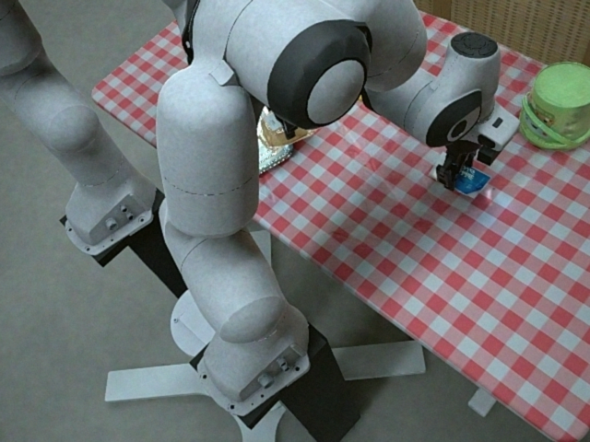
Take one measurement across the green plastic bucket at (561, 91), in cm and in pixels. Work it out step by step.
True size ≈ 15.9 cm
Opposite edges: (555, 63), (555, 142)
Size in pixels = 142 - 63 = 79 px
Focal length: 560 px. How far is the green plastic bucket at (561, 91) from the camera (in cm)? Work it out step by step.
Depth = focal length * true size / size in pixels = 560 * 15.9 / 79 = 112.7 cm
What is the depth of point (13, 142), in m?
2.562
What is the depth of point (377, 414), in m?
1.651
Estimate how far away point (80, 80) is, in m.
2.694
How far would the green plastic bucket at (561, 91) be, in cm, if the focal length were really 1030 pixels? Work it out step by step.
Depth = focal length * true size / size in pixels = 1030 * 15.9 / 79 = 207.3 cm
